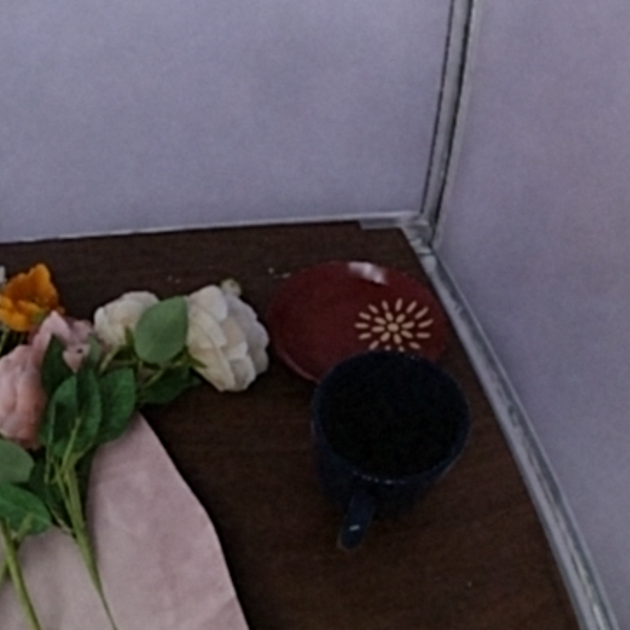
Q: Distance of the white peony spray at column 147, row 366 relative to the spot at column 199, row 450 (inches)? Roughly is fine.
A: 3 inches
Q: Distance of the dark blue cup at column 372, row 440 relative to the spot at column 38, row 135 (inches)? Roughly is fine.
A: 19 inches
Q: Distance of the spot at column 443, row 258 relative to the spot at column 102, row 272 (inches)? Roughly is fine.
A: 17 inches
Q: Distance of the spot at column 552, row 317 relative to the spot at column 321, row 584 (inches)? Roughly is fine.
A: 11 inches
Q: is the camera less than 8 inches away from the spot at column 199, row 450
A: no
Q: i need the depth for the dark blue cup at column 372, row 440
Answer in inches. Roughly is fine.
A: 12 inches
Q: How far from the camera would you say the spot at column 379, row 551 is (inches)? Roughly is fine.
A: 10 inches
